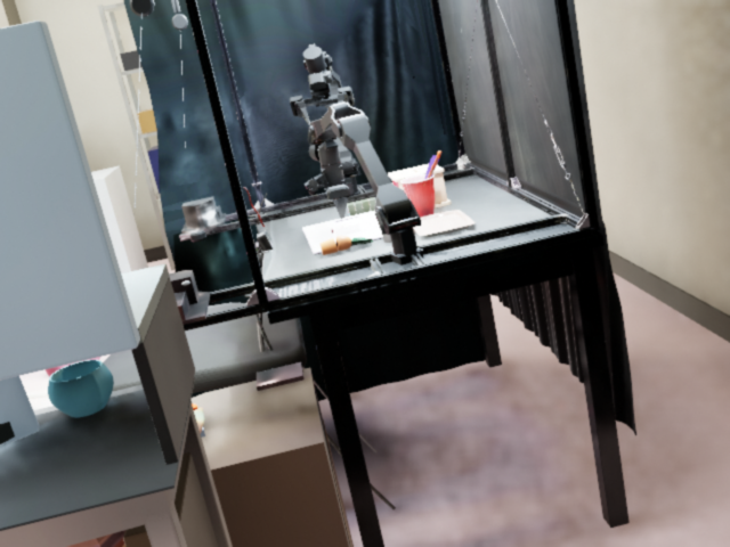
How far does the tray at (454,218) lie from the point of view of this shot?
2.28 m.
What's the distance between the tray at (454,218) and the teal tub at (89,391)?
1.17 m.
Distance of the spot at (529,51) from the lens?
2.05 m.
In this picture, how far from the camera is the teal tub at (89,391)?
1.42 m.
